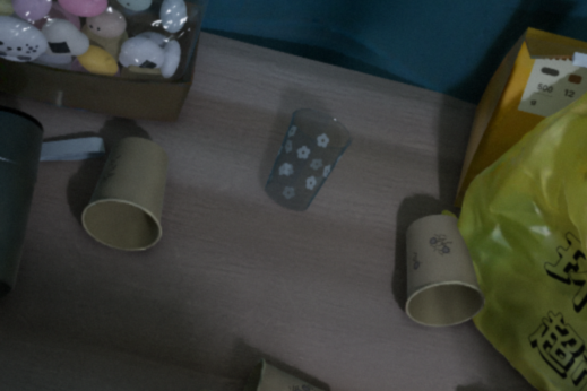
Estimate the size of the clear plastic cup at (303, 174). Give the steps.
Real size ≈ 9.4 cm
Opposite edges: (291, 209), (327, 114)
Apparent size = sqrt((327 - 291)^2 + (209 - 114)^2) = 102 px
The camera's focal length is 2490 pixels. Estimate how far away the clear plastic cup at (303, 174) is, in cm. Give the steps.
Depth = focal length * real size / apparent size = 2490 * 9.4 / 102 = 229.5 cm
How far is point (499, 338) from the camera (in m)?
2.269
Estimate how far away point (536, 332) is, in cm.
224.3
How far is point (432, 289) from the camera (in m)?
2.299
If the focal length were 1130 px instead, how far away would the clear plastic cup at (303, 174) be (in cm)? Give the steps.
Depth = focal length * real size / apparent size = 1130 * 9.4 / 102 = 104.1 cm
